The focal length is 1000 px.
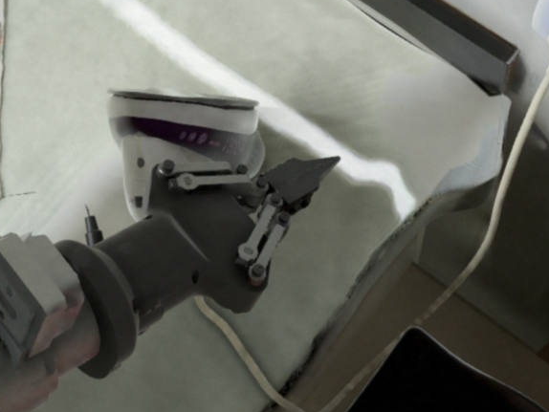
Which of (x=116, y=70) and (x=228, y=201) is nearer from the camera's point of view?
(x=228, y=201)

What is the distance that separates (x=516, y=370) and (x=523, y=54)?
3.216ft

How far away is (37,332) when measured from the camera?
0.42m

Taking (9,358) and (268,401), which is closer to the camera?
(9,358)

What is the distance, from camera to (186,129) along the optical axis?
701mm

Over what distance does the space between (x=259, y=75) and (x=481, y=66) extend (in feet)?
0.67

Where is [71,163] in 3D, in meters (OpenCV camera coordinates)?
(-0.187, -0.039, 0.918)

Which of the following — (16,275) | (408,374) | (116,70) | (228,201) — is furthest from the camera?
(116,70)

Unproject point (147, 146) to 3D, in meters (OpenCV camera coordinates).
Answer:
(-0.087, -0.041, 0.686)

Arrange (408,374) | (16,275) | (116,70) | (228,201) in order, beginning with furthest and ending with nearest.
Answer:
(116,70)
(408,374)
(228,201)
(16,275)

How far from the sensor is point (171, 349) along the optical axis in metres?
0.86

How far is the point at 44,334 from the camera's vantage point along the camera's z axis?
1.397ft

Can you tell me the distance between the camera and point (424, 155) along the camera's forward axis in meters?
0.89

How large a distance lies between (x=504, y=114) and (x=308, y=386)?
0.82 meters

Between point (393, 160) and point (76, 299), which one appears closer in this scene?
point (76, 299)

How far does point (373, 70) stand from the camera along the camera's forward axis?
0.92 m

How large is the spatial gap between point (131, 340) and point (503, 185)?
0.39 m

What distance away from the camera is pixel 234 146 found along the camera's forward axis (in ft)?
2.54

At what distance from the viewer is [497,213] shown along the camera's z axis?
81.2 cm

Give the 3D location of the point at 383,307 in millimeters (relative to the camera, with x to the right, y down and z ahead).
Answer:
(190, 178, 1751)

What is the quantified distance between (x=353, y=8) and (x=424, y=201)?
0.651 feet

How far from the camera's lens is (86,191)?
0.91 meters

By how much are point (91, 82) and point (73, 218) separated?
0.13 meters
